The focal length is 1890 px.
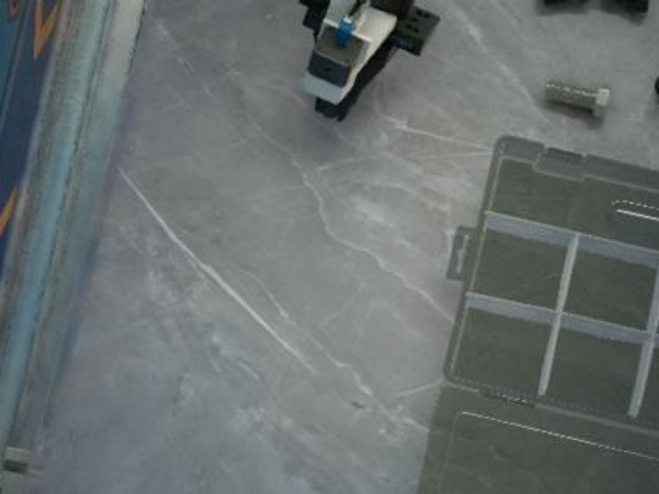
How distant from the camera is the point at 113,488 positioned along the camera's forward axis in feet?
4.880

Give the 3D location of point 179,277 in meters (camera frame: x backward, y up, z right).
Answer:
(-1.514, -0.024, -0.120)

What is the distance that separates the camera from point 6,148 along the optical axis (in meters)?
1.516

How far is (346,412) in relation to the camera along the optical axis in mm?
1490

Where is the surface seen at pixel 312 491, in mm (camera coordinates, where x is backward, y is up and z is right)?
(-1481, -192, -13)

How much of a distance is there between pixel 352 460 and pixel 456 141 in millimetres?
270

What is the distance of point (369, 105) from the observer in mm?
1534

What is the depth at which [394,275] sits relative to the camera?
1.508 metres

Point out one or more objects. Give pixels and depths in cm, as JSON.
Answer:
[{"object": "silver screw", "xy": [590, 96], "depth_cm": 151.1}]

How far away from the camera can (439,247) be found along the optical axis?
4.955 feet

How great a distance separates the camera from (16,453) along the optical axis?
4.962ft

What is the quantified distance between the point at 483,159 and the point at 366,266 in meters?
0.128

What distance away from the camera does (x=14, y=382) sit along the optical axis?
155.0 centimetres

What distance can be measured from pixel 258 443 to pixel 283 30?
0.338 metres

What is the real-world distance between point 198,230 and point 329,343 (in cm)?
14.0
